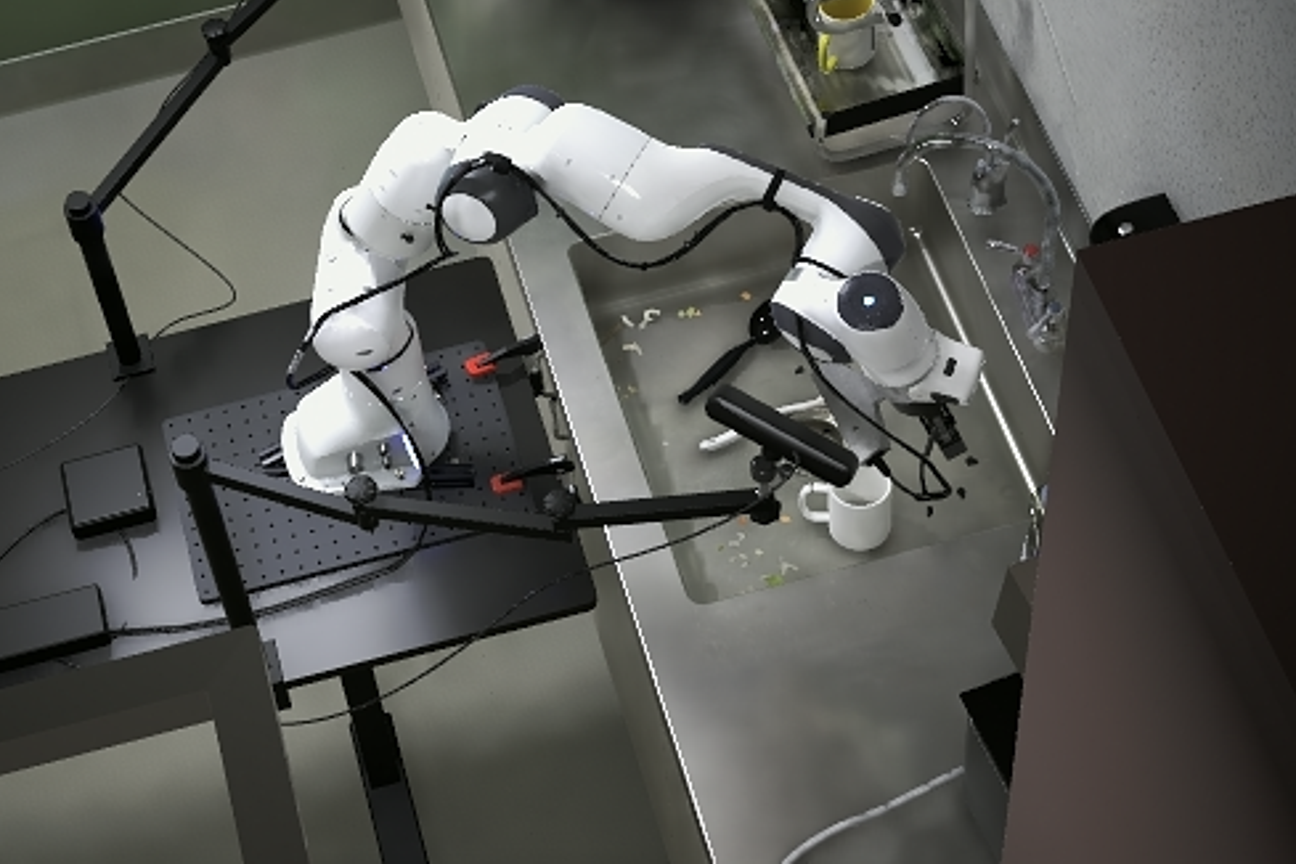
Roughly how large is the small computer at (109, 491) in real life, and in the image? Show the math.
Real size ≈ 11.5 cm
Endpoints: (66, 502), (150, 481)
Size in pixels = √((150 - 66)² + (502 - 481)²) = 87 px
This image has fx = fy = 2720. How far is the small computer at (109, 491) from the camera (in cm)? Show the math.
Depth = focal length · real size / size in pixels = 2720 · 11.5 / 87 = 359.5 cm
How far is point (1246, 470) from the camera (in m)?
1.314
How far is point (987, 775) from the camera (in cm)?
313.5
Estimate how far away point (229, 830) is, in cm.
434.0
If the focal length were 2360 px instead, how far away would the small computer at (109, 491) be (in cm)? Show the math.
Depth = focal length · real size / size in pixels = 2360 · 11.5 / 87 = 312.0 cm
